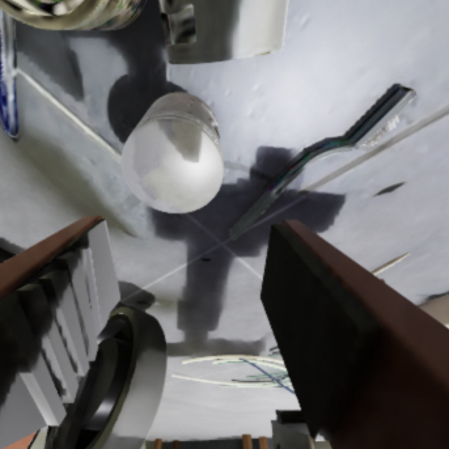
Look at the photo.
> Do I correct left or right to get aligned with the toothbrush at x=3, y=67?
Left.
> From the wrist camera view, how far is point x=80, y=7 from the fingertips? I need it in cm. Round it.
Around 9 centimeters.
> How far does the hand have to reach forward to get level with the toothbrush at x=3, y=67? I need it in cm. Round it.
Around 10 centimeters.
